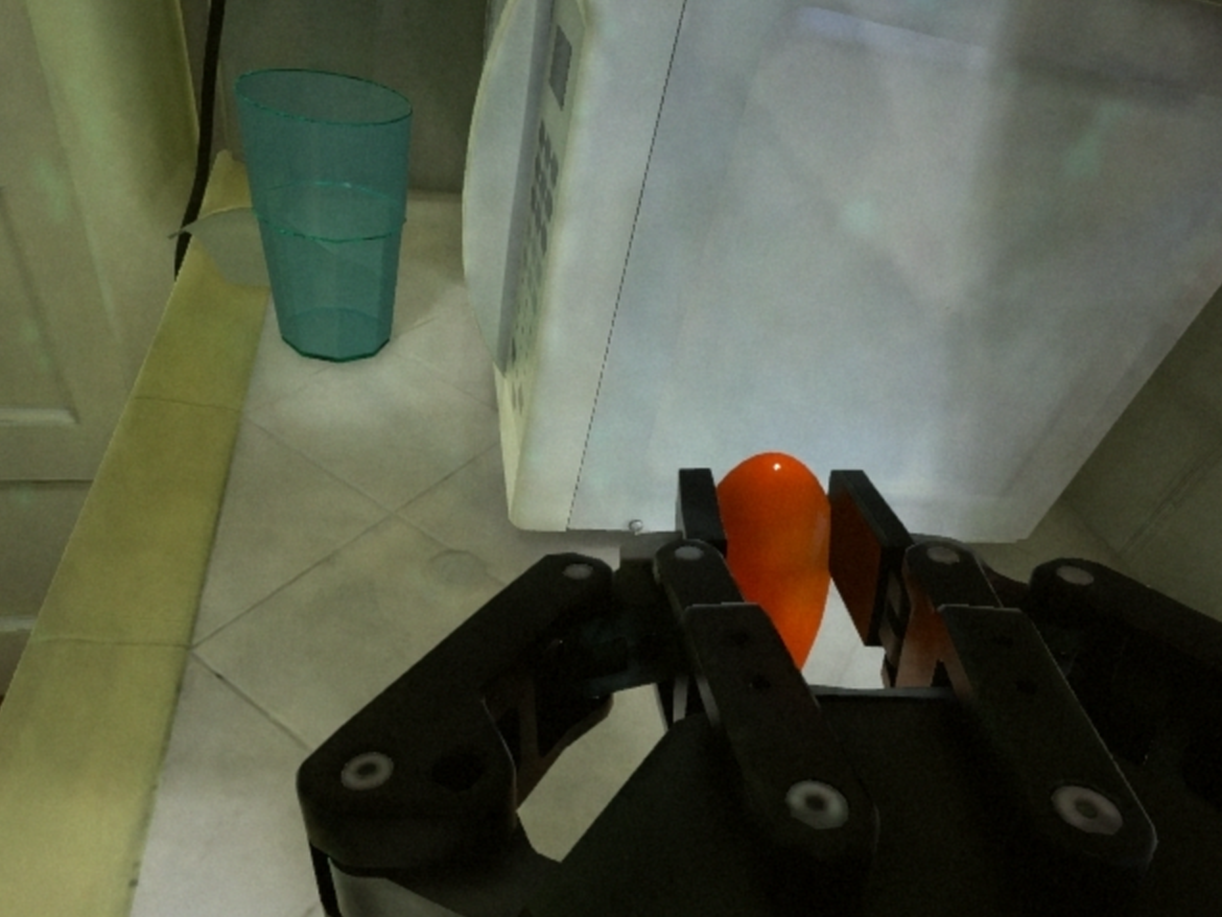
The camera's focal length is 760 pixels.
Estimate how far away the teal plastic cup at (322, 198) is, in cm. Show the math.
Real span: about 15.8 cm
Edges: (322, 71), (322, 360)
Apparent span = 360 - 71 = 289 px
Distance from the camera = focal length * real span / apparent span = 760 * 15.8 / 289 = 41.6 cm
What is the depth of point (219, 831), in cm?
24.7
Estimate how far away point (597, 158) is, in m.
0.242
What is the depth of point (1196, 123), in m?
0.270
